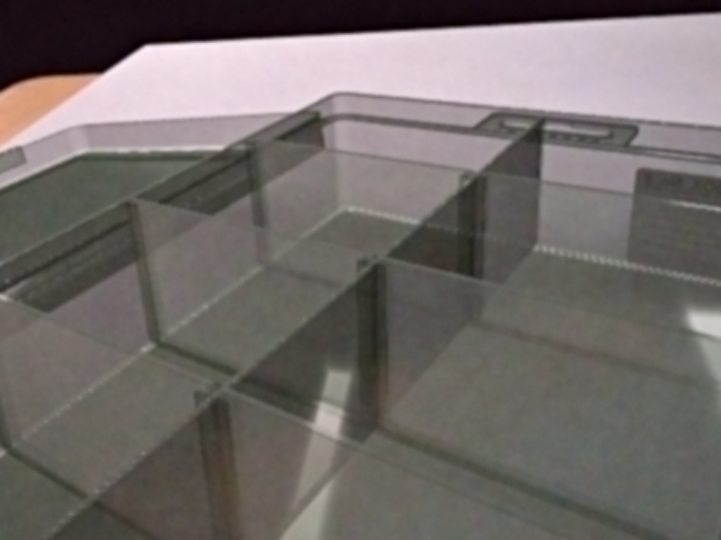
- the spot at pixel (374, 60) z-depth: 46.3 centimetres
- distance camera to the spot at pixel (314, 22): 130.3 centimetres
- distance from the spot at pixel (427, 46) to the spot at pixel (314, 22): 87.2 centimetres
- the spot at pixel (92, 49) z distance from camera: 136.3 centimetres
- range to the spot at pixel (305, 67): 45.9 centimetres
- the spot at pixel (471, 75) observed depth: 42.4 centimetres
